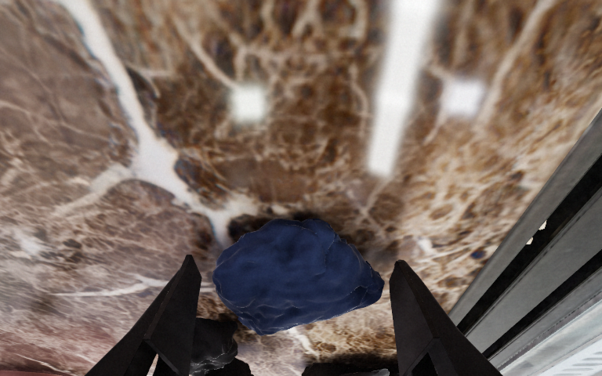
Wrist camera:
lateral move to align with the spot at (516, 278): right: 9.3 cm
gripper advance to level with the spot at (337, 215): 0.6 cm
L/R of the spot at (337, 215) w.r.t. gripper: right
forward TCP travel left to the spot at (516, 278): 0.7 cm
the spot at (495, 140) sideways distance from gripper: right: 5.3 cm
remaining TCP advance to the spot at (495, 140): 0.6 cm
